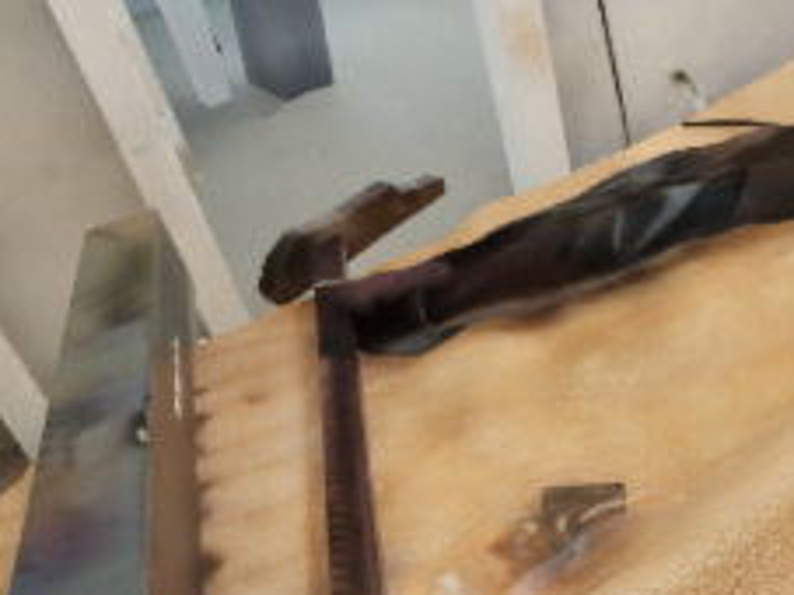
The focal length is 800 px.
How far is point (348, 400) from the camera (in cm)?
47.6
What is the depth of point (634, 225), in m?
0.537
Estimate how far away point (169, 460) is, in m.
0.440
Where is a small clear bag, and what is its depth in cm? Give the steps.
Position in the image: (540, 544)
Edge pixels: (455, 594), (627, 479)
Size in pixels = √((627 − 455)² + (594 − 479)²) = 207 px
Actual size ≈ 9.9 cm
Depth = focal length × actual size ÷ size in pixels = 800 × 9.9 ÷ 207 = 38.3 cm
